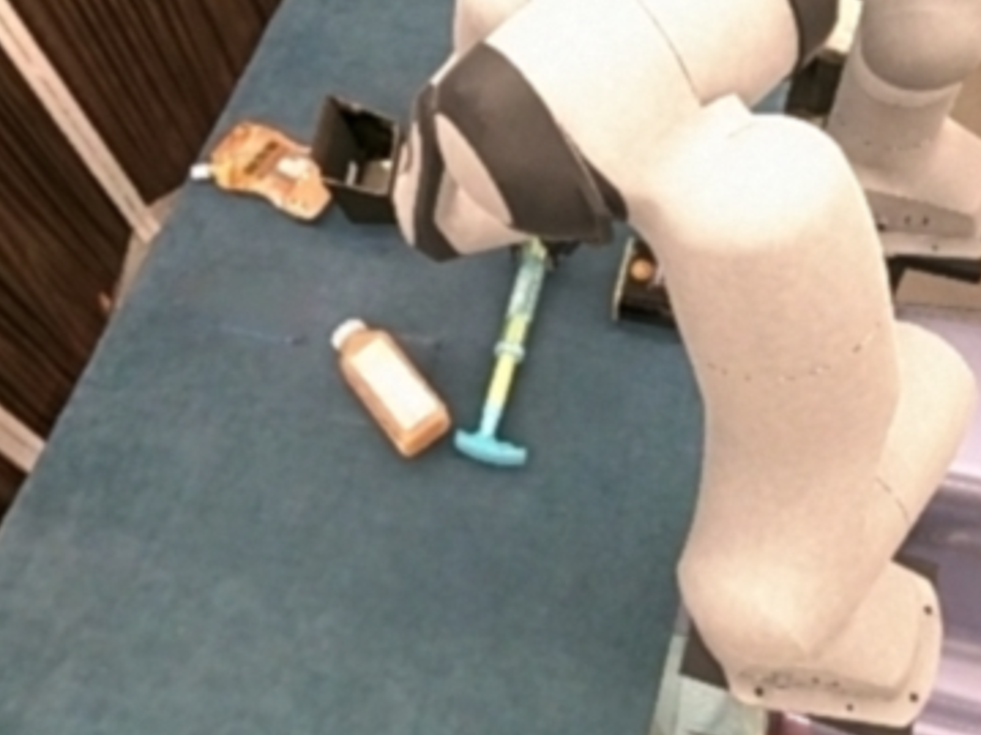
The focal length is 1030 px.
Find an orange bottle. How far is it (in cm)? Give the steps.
Position in the image: (378, 367)
Endpoints: (350, 334), (431, 439)
Apparent span = √((431 − 350)² + (439 − 334)²) = 133 px
True span ≈ 14.6 cm
Distance from the camera = focal length × true span ÷ apparent span = 1030 × 14.6 ÷ 133 = 113.1 cm
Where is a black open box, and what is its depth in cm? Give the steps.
Position in the image: (351, 135)
Endpoints: (349, 221), (364, 109)
Apparent span = √((364 − 349)² + (221 − 109)²) = 113 px
True span ≈ 13.5 cm
Distance from the camera = focal length × true span ÷ apparent span = 1030 × 13.5 ÷ 113 = 123.1 cm
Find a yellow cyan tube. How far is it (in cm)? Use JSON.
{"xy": [528, 285], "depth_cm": 115.3}
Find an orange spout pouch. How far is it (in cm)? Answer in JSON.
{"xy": [241, 162], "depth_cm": 130.3}
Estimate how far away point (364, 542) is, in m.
1.057
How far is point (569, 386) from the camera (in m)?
1.118
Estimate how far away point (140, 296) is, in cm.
124.4
